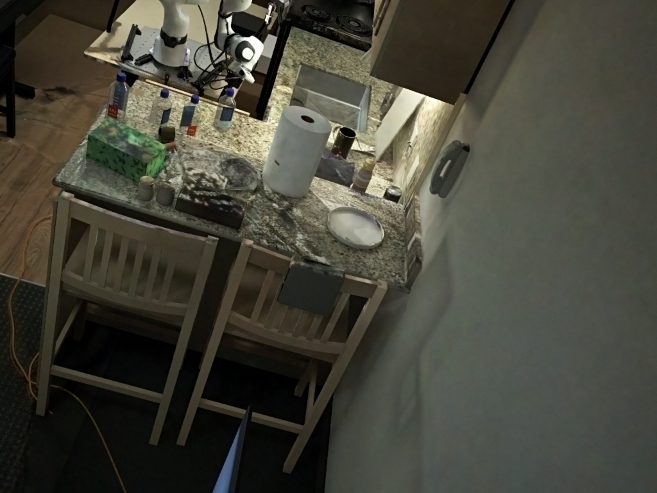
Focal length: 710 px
Not the pixel distance, the real one: how far is the white paper towel roll seen at 301,159 from the bar stool seen at 145,268 in meters? No need to be exact. Just the number.
0.7
Can you tell if the dark rectangular container seen at 197,202 is more than 1 m away from the camera?
yes
The clear bottle seen at 162,110 closer than 2 m to the lens?
no
How far is the green box seen at 113,147 from where the picture was taken in meters? No need to be exact. Just the number.
2.3
Give the depth of the bar stool seen at 145,268 relative to the camera. [meters] No need to be exact. Just the number.
2.5
how far away is the green box seen at 113,147 from the jar seen at 163,191
[meters] No need to be exact. Just the number.
0.2
Compute the depth of pixel 185,223 in camera coordinates. [meters] No need to be exact. Just the number.
2.3
Estimate the distance that separates the clear bottle seen at 162,110 and pixel 185,223. [meters] No need to be exact. Just the number.
0.6
